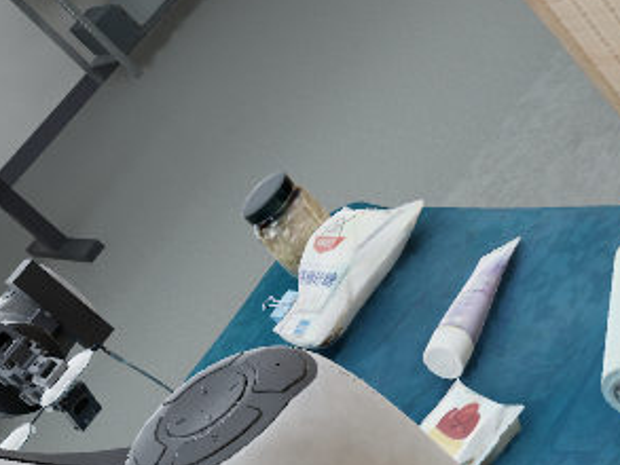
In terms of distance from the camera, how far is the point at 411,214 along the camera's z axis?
1499mm

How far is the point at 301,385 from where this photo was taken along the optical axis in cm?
51.5

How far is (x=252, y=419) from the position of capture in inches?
19.89

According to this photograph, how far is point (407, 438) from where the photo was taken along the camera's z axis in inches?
20.89

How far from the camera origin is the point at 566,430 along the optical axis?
110.4 centimetres

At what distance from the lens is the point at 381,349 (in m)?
1.406

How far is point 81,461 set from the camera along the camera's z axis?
63.9 centimetres

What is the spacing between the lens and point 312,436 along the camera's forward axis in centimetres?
50.5
